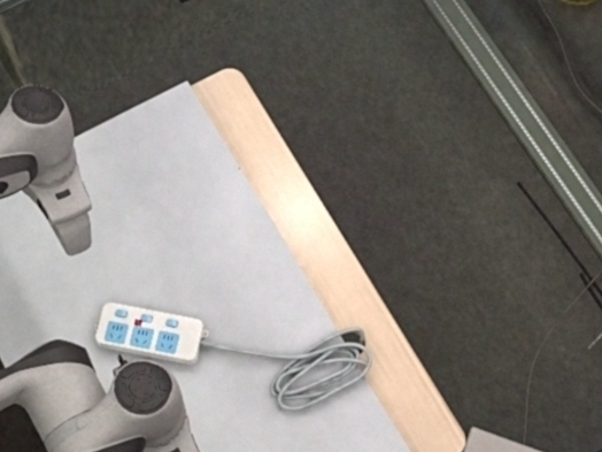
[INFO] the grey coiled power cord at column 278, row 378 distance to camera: 7.9 feet
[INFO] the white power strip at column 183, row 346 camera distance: 7.9 feet
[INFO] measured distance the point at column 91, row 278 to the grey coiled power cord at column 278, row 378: 1.2 feet
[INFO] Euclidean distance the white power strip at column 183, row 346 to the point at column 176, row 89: 1.6 feet
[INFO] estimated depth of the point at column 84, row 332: 8.0 feet
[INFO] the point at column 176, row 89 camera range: 8.5 feet
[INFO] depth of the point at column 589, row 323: 10.2 feet
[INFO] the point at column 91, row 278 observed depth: 8.1 feet
